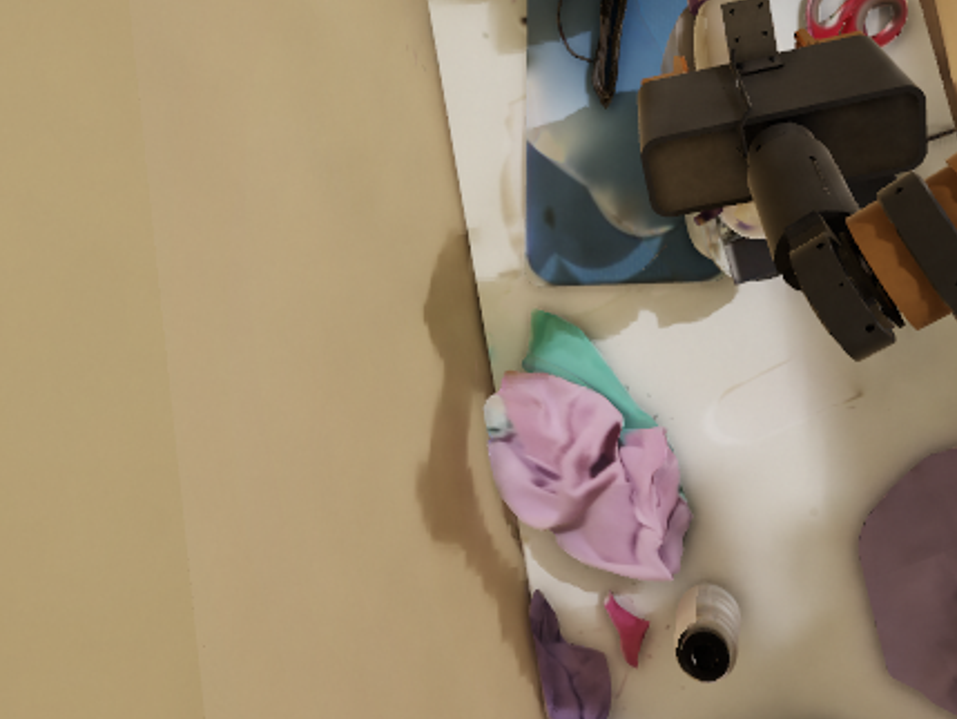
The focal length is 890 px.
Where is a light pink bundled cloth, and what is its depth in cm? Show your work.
Location: (540, 454)
Endpoints: (486, 426), (689, 527)
Apparent span = √((689 - 486)² + (527 - 426)²) = 227 px
Actual span ≈ 19.4 cm
Depth = focal length × actual span / apparent span = 890 × 19.4 / 227 = 76.1 cm
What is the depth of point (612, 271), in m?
0.813
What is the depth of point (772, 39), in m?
0.507
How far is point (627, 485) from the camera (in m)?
0.736
